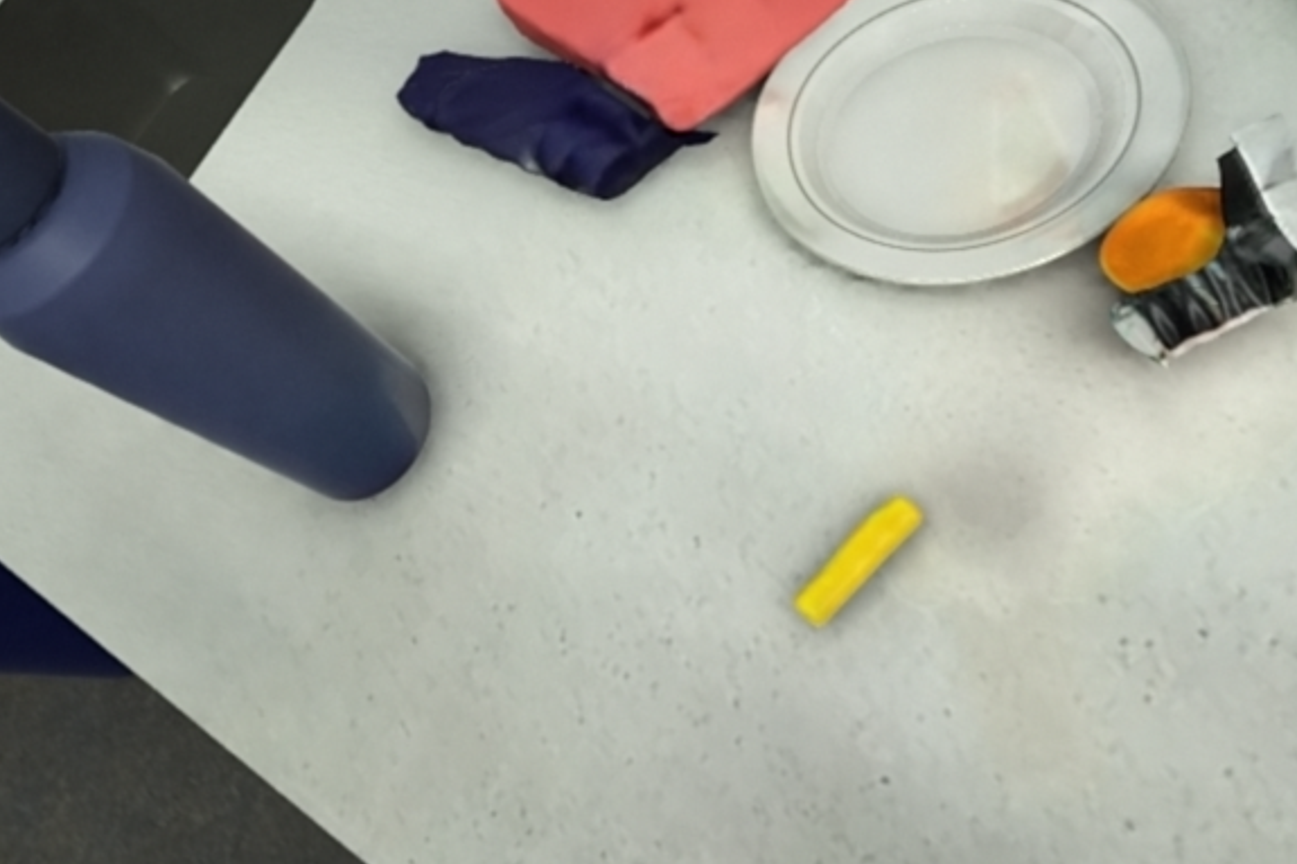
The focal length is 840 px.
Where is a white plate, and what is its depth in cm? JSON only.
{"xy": [1027, 111], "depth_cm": 33.2}
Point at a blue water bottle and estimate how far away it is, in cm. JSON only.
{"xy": [174, 285], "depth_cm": 24.6}
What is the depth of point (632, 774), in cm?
28.6
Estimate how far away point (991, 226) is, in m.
0.32
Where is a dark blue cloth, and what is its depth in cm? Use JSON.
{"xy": [522, 129], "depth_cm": 39.9}
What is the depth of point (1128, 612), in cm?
25.7
